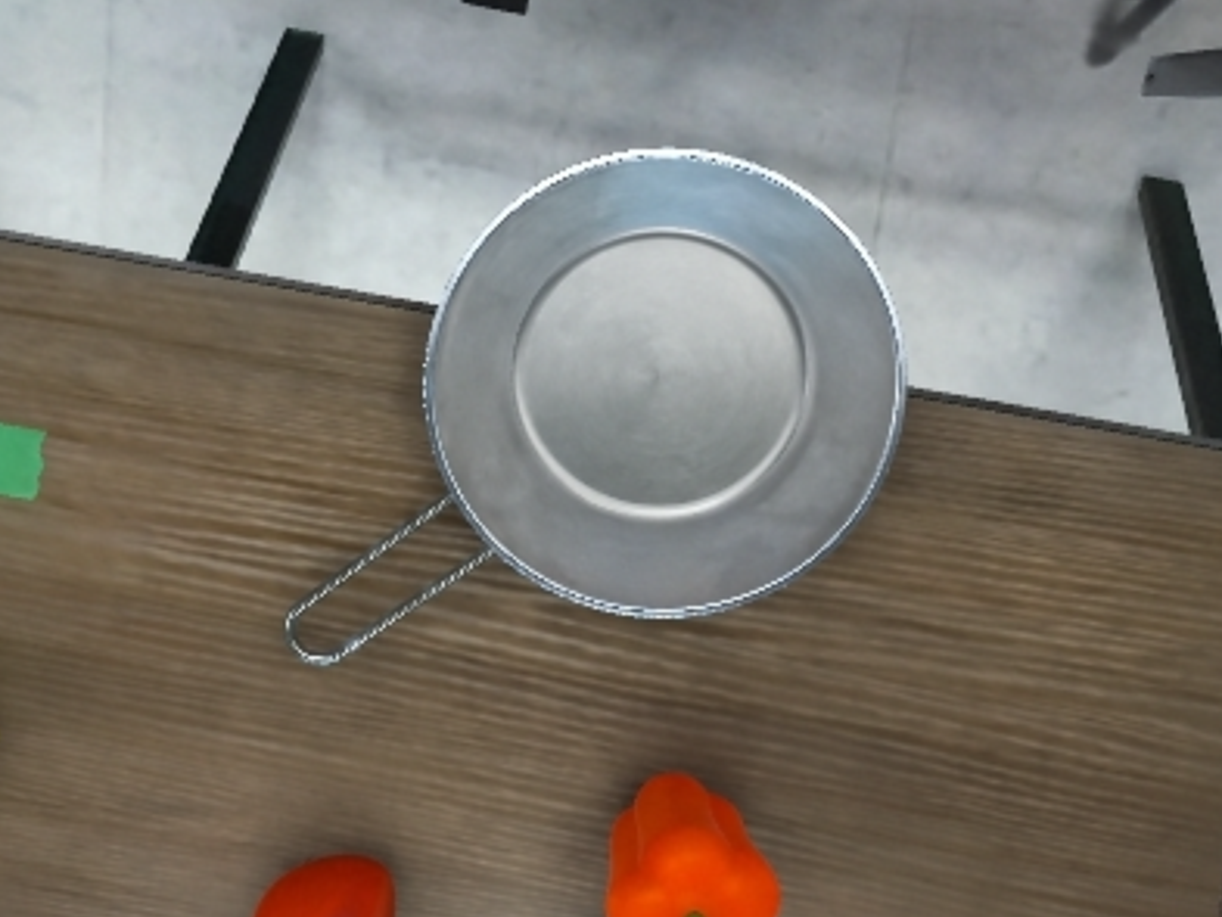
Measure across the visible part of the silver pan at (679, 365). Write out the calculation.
True span ≈ 12.8 cm
Edges: (552, 177), (610, 612)
Span in the image = √((610 - 552)² + (612 - 177)²) = 439 px
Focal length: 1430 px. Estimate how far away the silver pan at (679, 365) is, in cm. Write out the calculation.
Depth = focal length × true span / span in the image = 1430 × 12.8 / 439 = 41.7 cm
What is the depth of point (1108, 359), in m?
1.11
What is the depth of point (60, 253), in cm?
43.1
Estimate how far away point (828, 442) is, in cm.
42.2
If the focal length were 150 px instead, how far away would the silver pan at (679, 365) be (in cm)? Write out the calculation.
Depth = focal length × true span / span in the image = 150 × 12.8 / 439 = 4.4 cm
